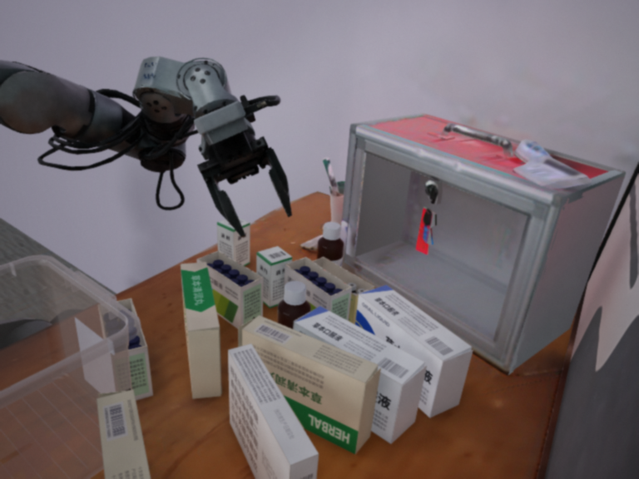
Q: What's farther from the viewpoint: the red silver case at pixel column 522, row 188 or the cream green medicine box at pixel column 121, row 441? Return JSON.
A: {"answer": "red silver case"}
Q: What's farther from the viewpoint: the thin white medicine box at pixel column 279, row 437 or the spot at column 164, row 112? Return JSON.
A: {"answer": "spot at column 164, row 112"}
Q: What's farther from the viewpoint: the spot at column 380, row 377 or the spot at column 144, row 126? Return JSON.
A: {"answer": "spot at column 144, row 126"}
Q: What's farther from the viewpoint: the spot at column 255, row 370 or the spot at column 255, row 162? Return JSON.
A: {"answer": "spot at column 255, row 162"}
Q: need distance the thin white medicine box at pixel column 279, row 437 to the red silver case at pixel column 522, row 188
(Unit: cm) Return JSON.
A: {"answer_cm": 37.6}
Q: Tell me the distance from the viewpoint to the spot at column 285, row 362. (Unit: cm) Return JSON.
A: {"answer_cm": 52.3}
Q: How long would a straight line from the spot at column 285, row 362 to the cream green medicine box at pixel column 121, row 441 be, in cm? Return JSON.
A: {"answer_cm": 17.7}
